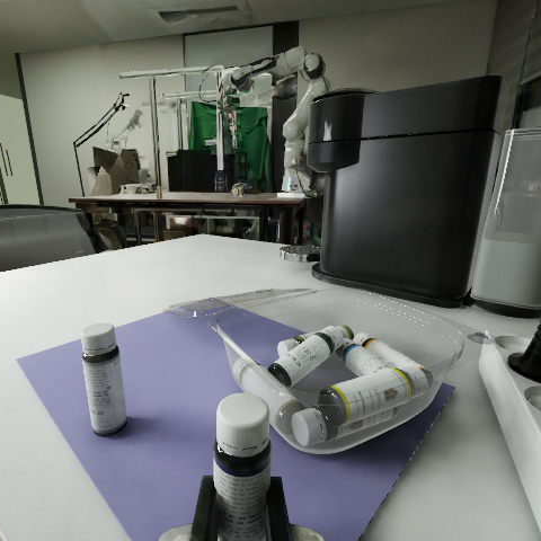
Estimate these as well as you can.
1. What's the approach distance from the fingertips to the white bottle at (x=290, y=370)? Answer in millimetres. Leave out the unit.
126
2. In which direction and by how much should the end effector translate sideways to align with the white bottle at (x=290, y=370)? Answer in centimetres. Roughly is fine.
right by 4
